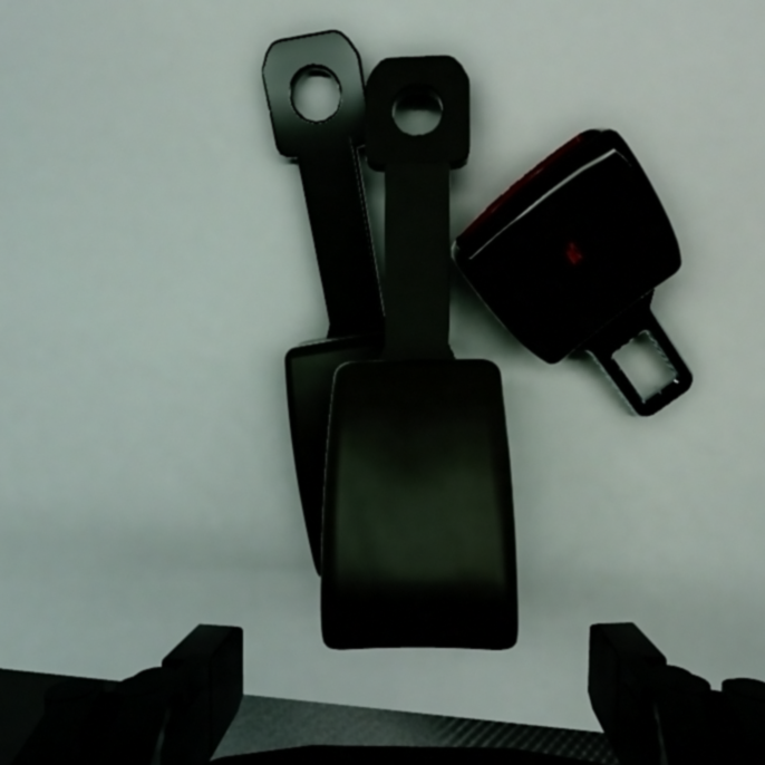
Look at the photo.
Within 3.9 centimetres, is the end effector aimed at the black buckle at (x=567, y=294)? Nope
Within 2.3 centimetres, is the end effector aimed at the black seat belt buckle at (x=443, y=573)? Yep
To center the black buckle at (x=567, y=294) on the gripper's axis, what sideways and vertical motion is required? Move the gripper 4.0 centimetres to the right and 8.0 centimetres up.
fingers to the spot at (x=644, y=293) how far 11.5 centimetres from the fingertips.
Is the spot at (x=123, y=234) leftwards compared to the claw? Yep
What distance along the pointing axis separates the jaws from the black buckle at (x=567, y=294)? 4.9 centimetres or so.
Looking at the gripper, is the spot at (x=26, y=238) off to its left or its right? Left, that's it.
